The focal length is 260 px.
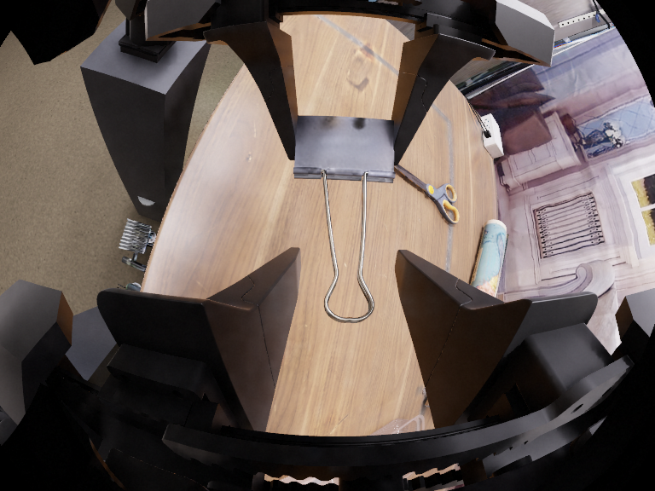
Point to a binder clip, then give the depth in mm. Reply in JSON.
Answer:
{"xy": [373, 158], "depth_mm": 127}

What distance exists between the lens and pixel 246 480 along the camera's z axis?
0.101ft

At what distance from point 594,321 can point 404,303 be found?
64.3 centimetres

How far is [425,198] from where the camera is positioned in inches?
18.08

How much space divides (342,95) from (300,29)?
6.04 inches

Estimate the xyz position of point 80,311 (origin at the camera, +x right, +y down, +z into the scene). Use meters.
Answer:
(-0.983, 0.263, 0.700)

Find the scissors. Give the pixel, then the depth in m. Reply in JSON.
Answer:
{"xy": [429, 191], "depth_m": 0.449}

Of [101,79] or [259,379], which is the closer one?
[259,379]

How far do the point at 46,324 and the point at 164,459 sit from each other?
0.03 meters

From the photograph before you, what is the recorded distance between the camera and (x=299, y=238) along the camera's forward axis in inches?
12.24

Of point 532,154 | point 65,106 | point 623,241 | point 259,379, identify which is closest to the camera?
point 259,379

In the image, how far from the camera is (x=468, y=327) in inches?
2.23

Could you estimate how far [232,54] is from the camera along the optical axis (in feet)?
3.81

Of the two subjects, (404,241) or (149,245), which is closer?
(404,241)

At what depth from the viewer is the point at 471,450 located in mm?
26

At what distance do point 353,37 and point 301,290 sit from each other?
497 mm

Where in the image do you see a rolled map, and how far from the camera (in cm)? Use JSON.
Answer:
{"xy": [486, 268], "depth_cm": 49.4}

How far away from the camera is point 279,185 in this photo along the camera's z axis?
0.995 ft

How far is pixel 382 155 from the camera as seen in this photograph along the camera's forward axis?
0.415 feet

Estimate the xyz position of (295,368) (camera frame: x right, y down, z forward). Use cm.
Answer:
(-3.8, 14.6, 28.7)
